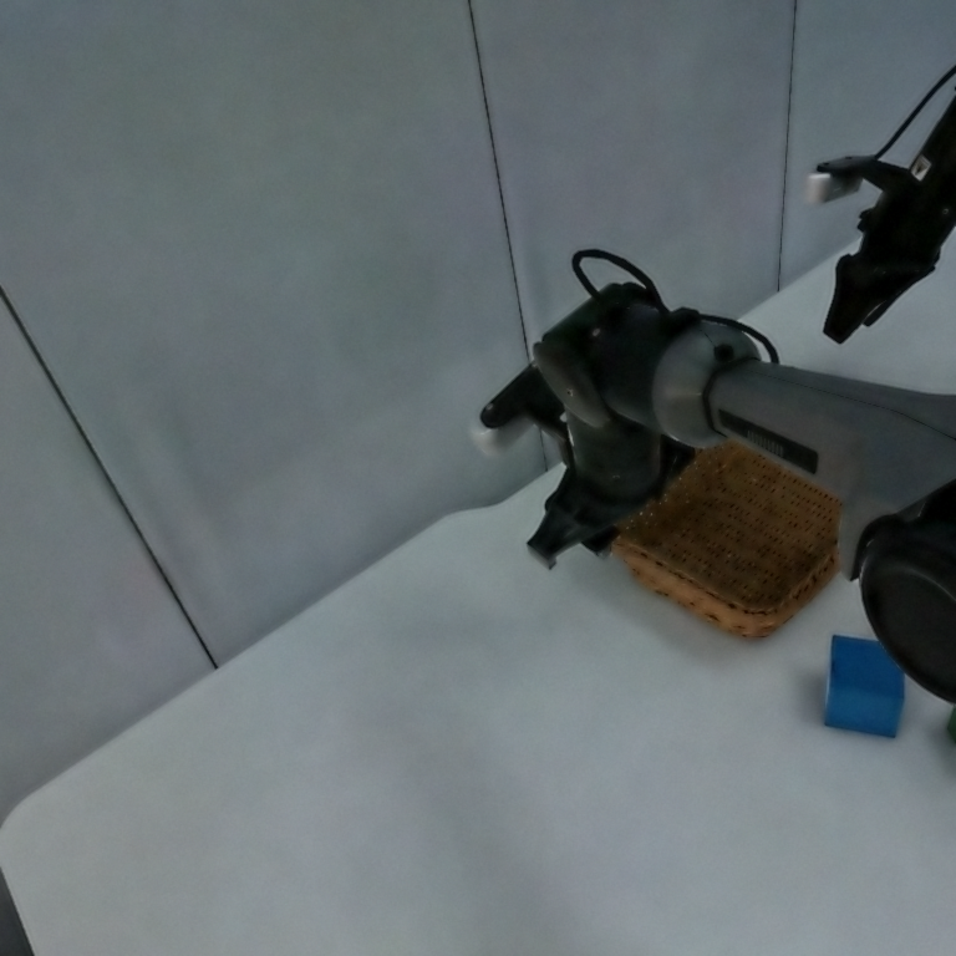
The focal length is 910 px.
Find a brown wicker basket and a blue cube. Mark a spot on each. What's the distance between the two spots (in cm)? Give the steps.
Brown wicker basket: pixel (732, 610), depth ≈ 69.6 cm
Blue cube: pixel (871, 705), depth ≈ 64.9 cm
Difference in the image plane ≈ 10.6 cm
Depth difference = 69.6 - 64.9 = 4.7 cm
Straight-line distance = √(difference in the image plane² + depth difference²) = √(10.6² + 4.7²) = 11.6 cm
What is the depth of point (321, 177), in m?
0.679
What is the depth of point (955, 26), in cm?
112.9
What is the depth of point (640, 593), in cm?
80.9
